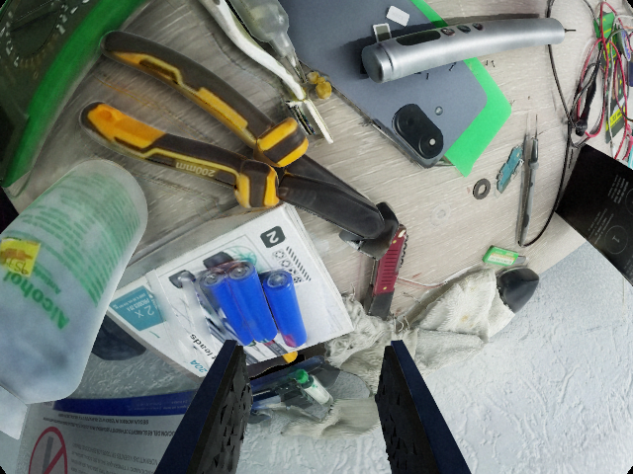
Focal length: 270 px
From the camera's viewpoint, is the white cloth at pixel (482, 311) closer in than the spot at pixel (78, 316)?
no
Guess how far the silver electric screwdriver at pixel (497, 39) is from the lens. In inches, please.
~3.9 in
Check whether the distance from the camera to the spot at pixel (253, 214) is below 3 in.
no
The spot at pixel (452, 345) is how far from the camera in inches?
~9.0 in
